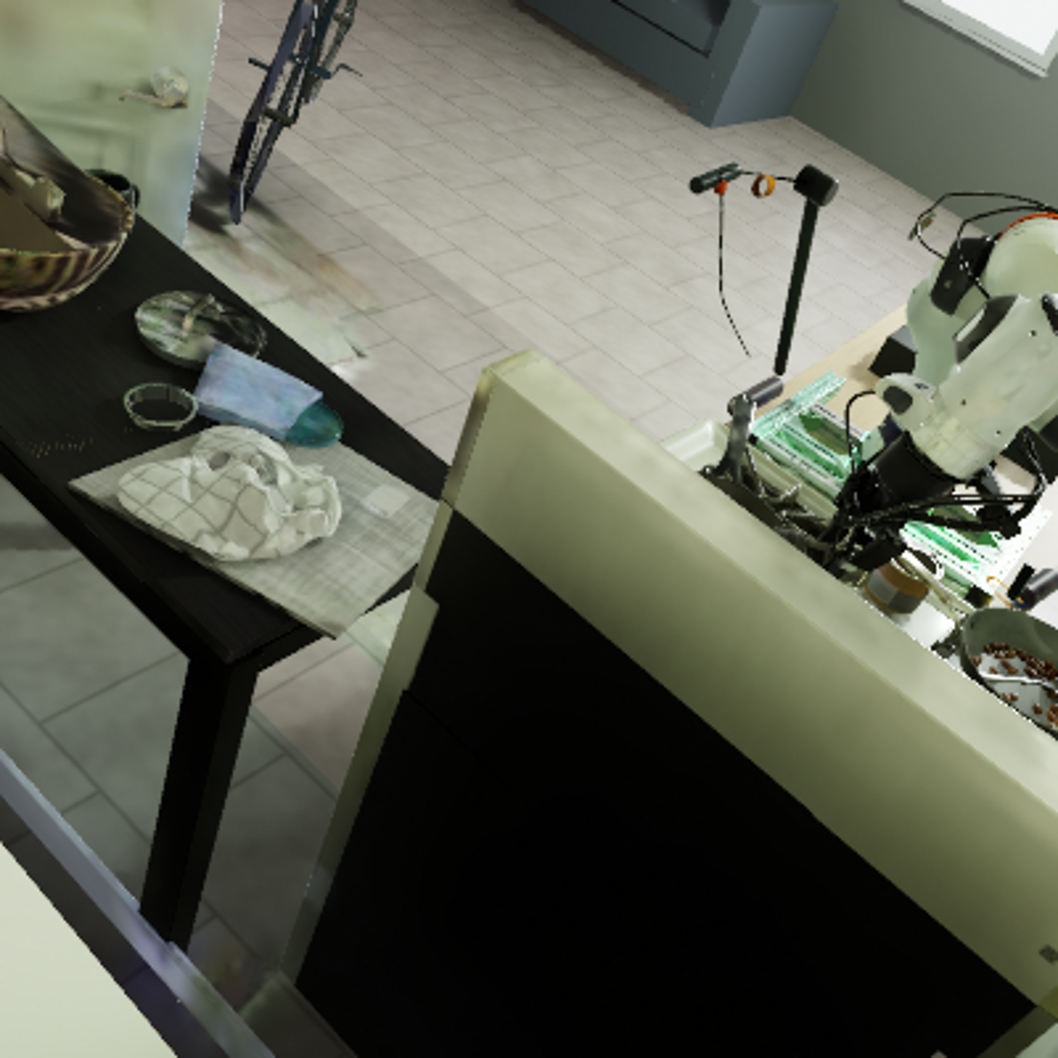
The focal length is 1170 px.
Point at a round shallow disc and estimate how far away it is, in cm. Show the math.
Pixel: (186, 316)
Opposite edges: (138, 330), (261, 330)
Apparent size = 261 - 138 = 123 px
Physical size ≈ 18.3 cm
Distance from the camera = focal length · physical size / apparent size = 1170 · 18.3 / 123 = 174.1 cm
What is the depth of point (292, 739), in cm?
220.7
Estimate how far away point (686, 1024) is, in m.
1.288
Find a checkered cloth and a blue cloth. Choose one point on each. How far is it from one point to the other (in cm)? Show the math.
Checkered cloth: pixel (279, 519), depth ≈ 148.0 cm
Blue cloth: pixel (239, 382), depth ≈ 169.4 cm
Difference in the image plane ≈ 22.8 cm
Depth difference = 169.4 - 148.0 = 21.4 cm
Straight-line distance = √(difference in the image plane² + depth difference²) = √(22.8² + 21.4²) = 31.3 cm
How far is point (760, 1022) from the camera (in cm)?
122.0
